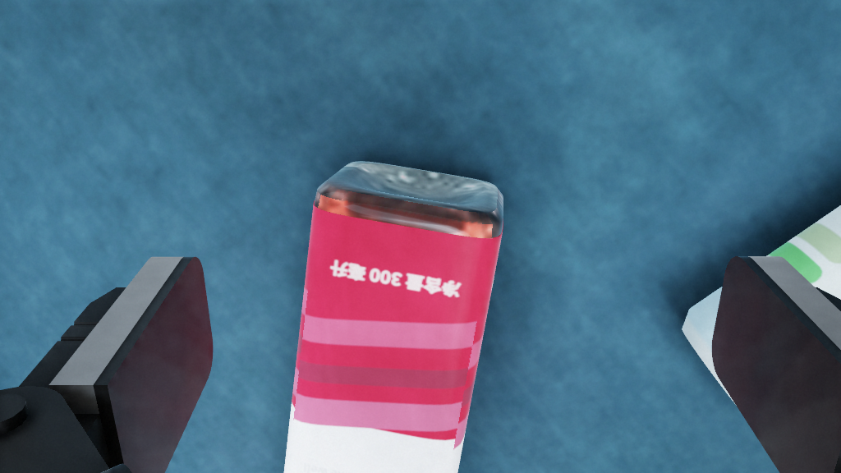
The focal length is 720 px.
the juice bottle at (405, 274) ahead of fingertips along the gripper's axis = 74 millimetres
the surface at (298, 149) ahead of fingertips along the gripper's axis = 140 millimetres
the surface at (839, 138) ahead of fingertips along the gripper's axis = 121 millimetres
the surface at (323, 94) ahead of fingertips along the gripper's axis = 142 millimetres
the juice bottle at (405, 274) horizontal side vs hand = Left
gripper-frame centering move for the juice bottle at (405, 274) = Left: 11 millimetres, down: 34 millimetres
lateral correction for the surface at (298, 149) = Left
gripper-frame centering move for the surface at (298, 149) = Left: 51 millimetres, down: 17 millimetres
